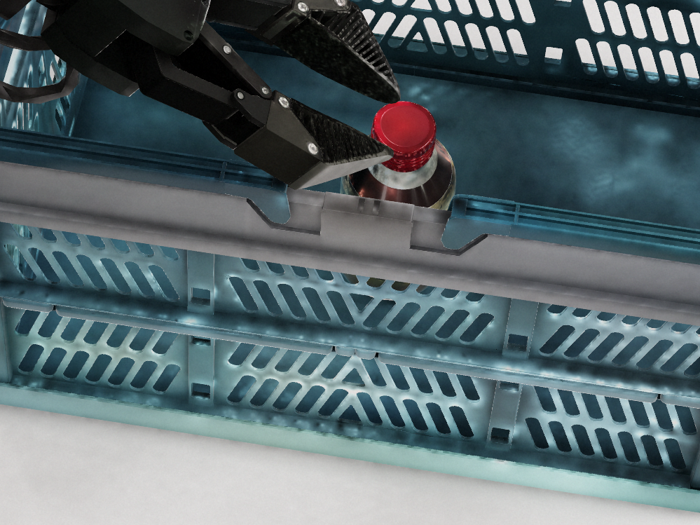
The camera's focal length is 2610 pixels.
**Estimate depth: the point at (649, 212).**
1.6 m

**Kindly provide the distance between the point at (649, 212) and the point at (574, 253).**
0.3 m

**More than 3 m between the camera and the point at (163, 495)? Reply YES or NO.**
NO

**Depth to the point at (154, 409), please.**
1.5 m

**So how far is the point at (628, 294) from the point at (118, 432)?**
0.3 m

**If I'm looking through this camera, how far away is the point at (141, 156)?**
1.3 m

